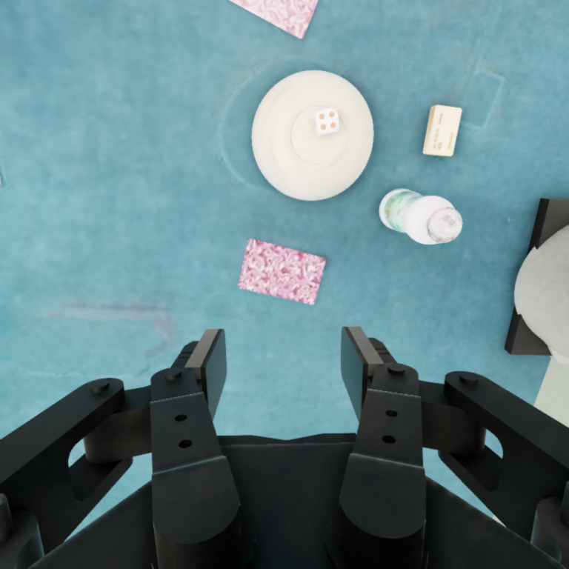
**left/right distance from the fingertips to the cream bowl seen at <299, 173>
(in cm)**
right: 1.6 centimeters

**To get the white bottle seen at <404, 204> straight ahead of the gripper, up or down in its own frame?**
up

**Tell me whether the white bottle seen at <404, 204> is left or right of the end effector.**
right

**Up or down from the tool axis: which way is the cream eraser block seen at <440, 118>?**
up

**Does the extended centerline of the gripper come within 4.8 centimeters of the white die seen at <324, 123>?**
no

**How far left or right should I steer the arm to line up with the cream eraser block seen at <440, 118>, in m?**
right: 0.146 meters

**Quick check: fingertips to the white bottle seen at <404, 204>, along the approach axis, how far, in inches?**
7.7 inches

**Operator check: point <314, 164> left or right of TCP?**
right

